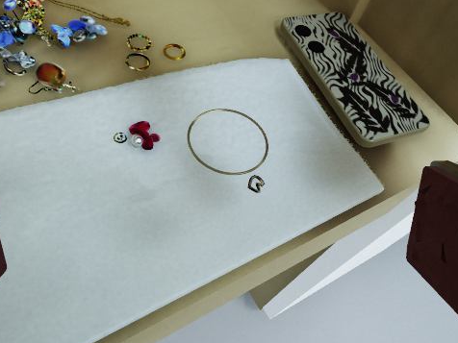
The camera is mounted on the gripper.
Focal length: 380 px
**Question:** The gripper needs to line up with the long white rectangular slab at (71, 270); what side-to-side move does that take in centimetres? Round it.
**Answer:** 8 left

**Question:** The blue earring at (82, 36): lateral and vertical shift needed to align the TCP in centimetres? Round it.
**Answer:** 10 left, then 4 up

**Question:** Please say if the phone at (353, 90) is on the left or right of the tool.
**Answer:** right

**Question:** Is the gripper currently to the right of pixel (271, 167), so that it must move left?
**Answer:** No

**Question:** In the gripper's frame, what is the left/right and up/down move toward pixel (322, 74) in centimetres? Round it.
**Answer:** 11 right, then 1 up

